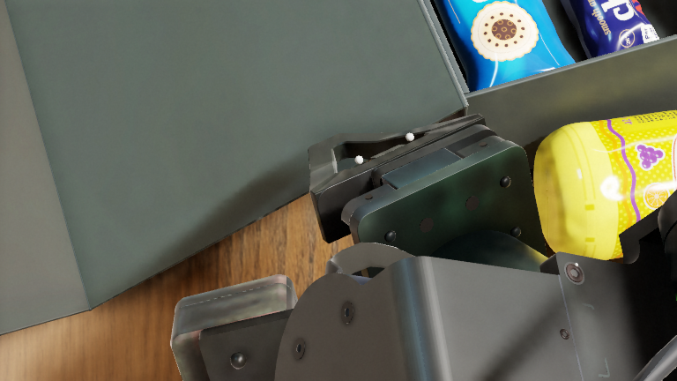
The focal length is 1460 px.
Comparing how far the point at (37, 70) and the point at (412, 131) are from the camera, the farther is the point at (37, 70).
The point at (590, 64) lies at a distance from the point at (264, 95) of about 135 mm.
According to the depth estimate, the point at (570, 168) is 587 mm from the camera.
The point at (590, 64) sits 584 mm from the camera.
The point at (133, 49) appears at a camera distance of 648 mm.
